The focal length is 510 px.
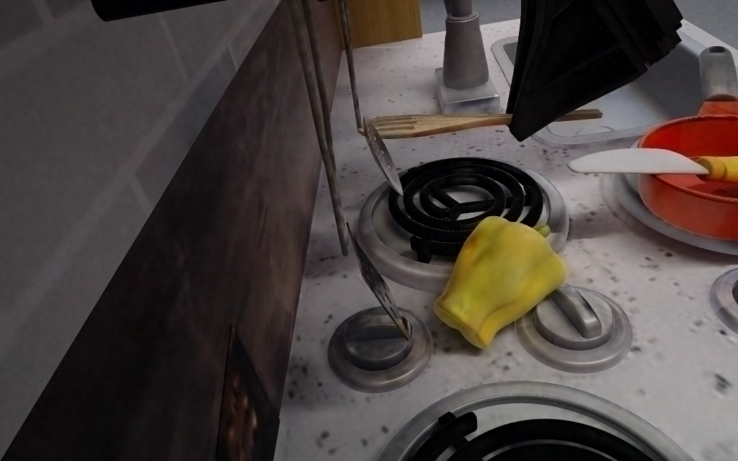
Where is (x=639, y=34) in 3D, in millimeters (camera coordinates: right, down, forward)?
(143, -103, 270)

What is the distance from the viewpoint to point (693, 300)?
0.844 feet

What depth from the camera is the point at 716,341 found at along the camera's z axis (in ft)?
0.776

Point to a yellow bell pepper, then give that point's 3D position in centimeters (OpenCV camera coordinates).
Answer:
[491,294], at (5.7, 2.9, 23.6)

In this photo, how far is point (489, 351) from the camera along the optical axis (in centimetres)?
25.3

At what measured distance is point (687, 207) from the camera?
0.846 feet

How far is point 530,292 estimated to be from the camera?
0.788 ft

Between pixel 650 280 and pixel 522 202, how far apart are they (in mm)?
83

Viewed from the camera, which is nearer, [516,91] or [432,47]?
[516,91]

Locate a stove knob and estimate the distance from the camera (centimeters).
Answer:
(571,309), 24.0 centimeters

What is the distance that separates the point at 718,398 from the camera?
0.215 m

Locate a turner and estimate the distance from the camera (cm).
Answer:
[331,173], 15.7 cm

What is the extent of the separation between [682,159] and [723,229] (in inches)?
1.74

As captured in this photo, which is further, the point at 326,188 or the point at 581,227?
the point at 326,188

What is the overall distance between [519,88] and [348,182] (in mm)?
151

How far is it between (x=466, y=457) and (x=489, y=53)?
1.582 feet

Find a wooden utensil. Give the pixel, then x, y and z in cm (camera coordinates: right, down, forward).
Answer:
(416,122), at (3.1, -6.9, 32.7)

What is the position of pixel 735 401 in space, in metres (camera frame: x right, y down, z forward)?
(0.152, 0.071, 0.213)

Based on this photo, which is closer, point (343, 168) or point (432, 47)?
point (343, 168)

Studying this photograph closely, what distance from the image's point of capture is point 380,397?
0.797ft

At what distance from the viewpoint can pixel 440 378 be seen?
24.6cm

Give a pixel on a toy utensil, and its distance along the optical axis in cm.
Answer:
(654, 159), 27.3 cm
